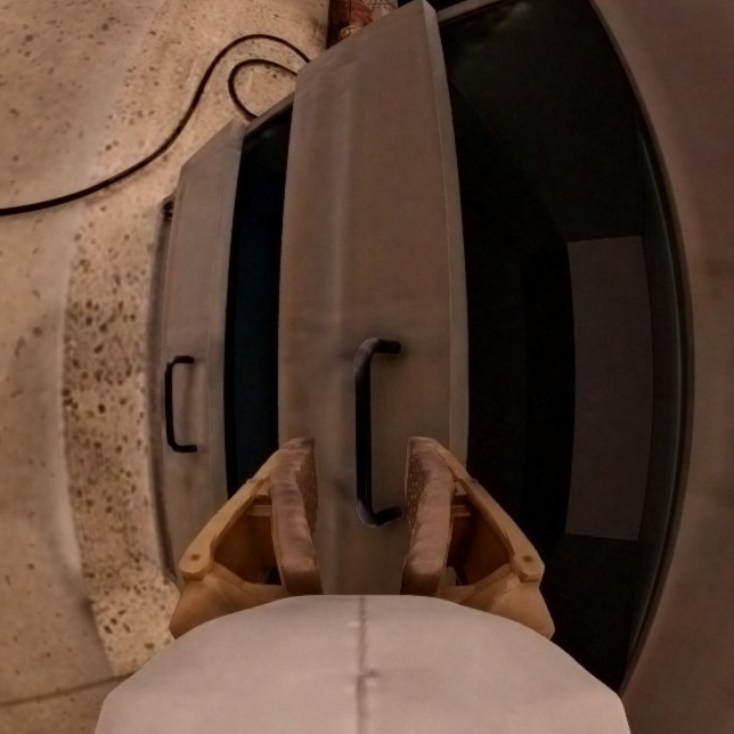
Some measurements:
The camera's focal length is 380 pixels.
What's the depth of the black wire basket at (332, 30) in this frame?
a) 56.3 cm b) 80.2 cm c) 114.2 cm
b
What's the depth of pixel (400, 385) in this frame?
a) 34.5 cm b) 20.3 cm
b
What's the depth of pixel (426, 221) in this frame?
a) 11.4 cm b) 33.2 cm c) 19.5 cm
c
What's the depth of pixel (429, 123) in this frame?
a) 19.3 cm b) 46.9 cm c) 30.1 cm
a
What's the depth of pixel (704, 200) in this frame?
a) 10.6 cm b) 21.5 cm
a
What's the depth of pixel (476, 193) in this frame?
a) 44.2 cm b) 69.0 cm
a
distance from the black wire basket at (332, 30) to pixel (394, 588)?
a) 127.3 cm b) 254.3 cm
a
So how far away from us is pixel (486, 222) in this picture?
a) 52.7 cm b) 92.4 cm
a
